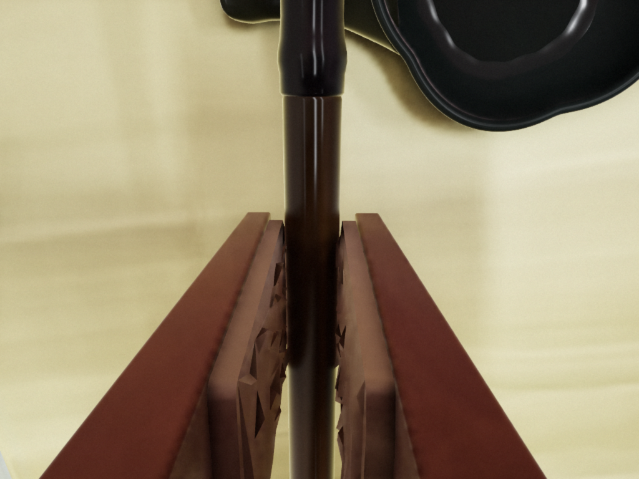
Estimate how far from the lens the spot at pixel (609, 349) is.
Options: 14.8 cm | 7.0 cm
14.8 cm

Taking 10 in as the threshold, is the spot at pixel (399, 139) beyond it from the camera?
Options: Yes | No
No

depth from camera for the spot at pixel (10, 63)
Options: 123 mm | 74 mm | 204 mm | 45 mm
123 mm

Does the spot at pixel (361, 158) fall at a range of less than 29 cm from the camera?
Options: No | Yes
Yes

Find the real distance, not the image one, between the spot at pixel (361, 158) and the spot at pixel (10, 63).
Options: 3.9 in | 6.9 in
3.9 in

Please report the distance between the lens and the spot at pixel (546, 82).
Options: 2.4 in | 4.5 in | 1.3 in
4.5 in

